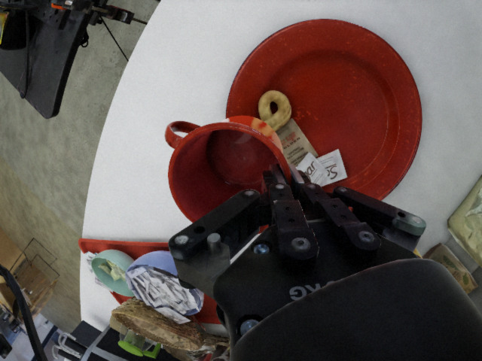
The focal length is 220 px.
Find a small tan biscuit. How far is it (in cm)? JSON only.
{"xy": [272, 96], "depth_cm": 23.7}
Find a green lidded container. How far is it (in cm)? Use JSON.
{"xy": [132, 347], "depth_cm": 45.1}
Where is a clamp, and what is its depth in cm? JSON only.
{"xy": [119, 14], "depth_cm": 24.5}
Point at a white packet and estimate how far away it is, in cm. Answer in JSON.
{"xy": [339, 172], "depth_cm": 27.6}
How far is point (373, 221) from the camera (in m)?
0.101
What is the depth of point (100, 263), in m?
0.404
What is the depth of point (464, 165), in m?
0.244
